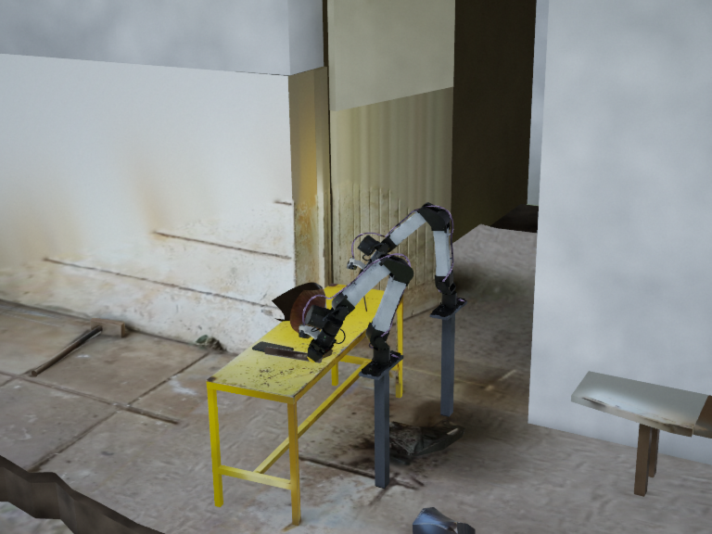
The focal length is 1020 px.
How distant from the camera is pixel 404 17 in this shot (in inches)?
191.93

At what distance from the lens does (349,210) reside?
489.9cm

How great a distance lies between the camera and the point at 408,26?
16.106 ft

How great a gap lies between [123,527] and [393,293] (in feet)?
4.362

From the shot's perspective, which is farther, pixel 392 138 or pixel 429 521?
pixel 392 138

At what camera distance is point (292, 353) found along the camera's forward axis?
12.300 feet

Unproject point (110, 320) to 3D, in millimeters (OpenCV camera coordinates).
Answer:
(-1271, 276, 5281)

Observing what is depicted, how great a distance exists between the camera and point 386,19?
478.5 centimetres

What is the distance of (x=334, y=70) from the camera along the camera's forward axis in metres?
4.622

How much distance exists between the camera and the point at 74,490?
4004 millimetres

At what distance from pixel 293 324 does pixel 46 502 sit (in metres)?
1.245

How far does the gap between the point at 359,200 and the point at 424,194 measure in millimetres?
493

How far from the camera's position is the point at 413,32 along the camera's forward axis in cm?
494.9

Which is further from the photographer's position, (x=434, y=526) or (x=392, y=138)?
(x=392, y=138)

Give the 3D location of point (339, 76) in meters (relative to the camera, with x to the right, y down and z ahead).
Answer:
(-0.074, -0.869, 4.648)

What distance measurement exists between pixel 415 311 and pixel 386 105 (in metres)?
1.171
